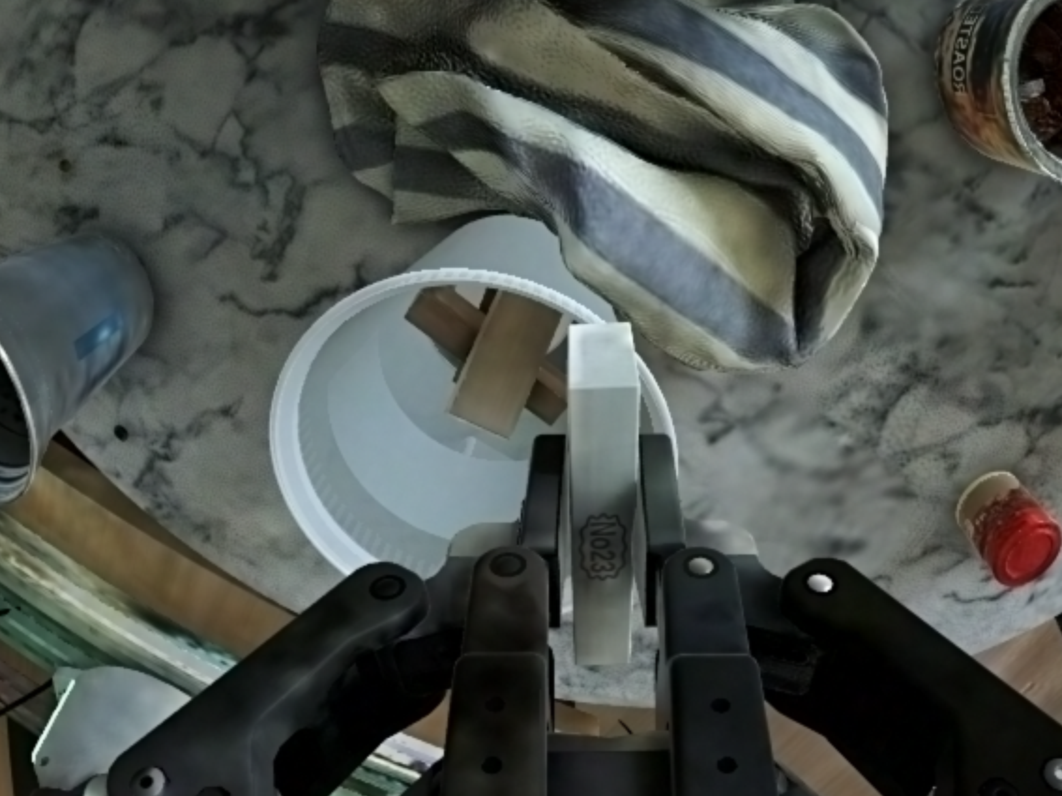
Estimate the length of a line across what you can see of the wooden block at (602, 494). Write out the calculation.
True size ≈ 1.3 cm
Edges: (569, 494), (636, 494)
Size in pixels = 636 - 569 = 67 px
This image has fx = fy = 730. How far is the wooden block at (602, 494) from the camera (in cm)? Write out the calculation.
Distance = focal length * true size / size in pixels = 730 * 1.3 / 67 = 14.2 cm
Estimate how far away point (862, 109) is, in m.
0.24
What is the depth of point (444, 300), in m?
0.29
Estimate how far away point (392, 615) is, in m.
0.10
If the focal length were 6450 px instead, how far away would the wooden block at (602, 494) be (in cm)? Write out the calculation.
Distance = focal length * true size / size in pixels = 6450 * 1.3 / 67 = 125.1 cm
